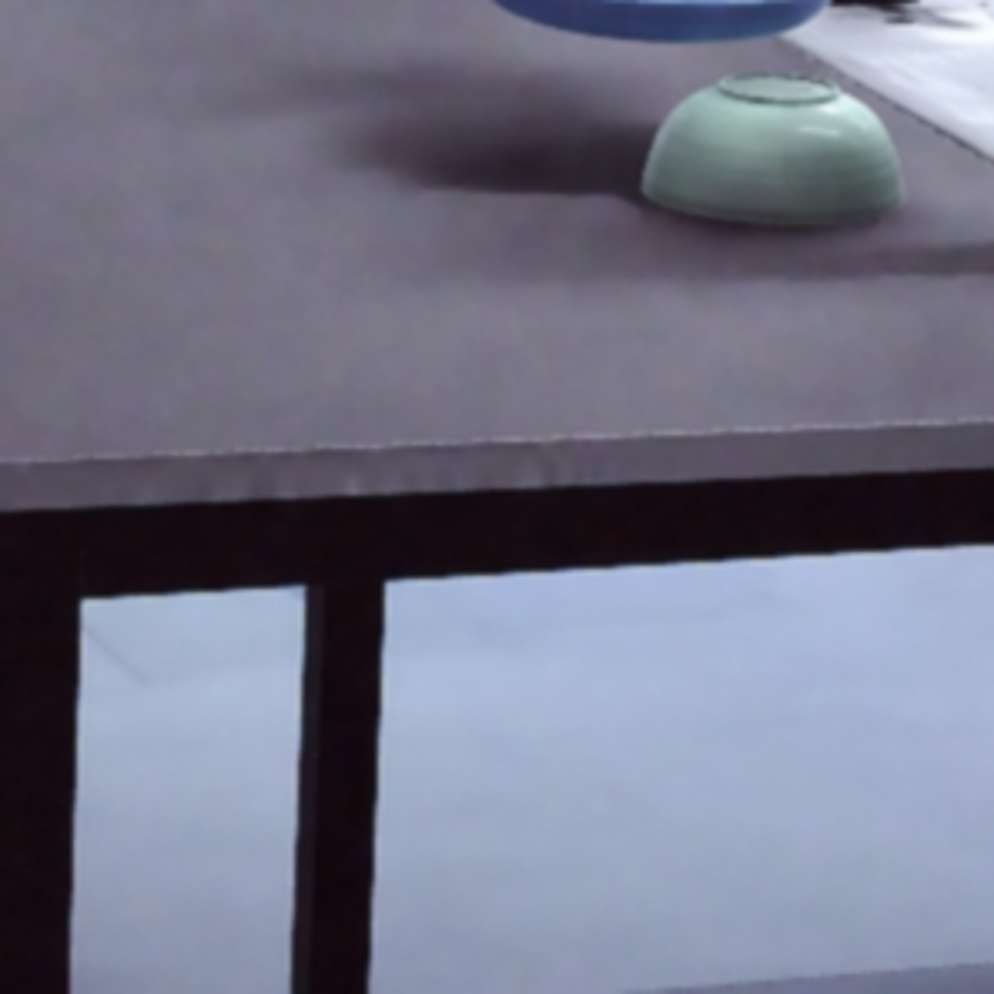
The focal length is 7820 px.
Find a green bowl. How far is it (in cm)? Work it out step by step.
Pixel: (717, 155)
Edge pixels: (653, 148), (893, 148)
Apparent span = 893 - 653 = 240 px
Actual span: about 12.2 cm
Depth = focal length * actual span / apparent span = 7820 * 12.2 / 240 = 397.5 cm
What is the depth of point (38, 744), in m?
3.474
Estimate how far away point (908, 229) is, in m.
3.943
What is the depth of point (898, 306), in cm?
378.4
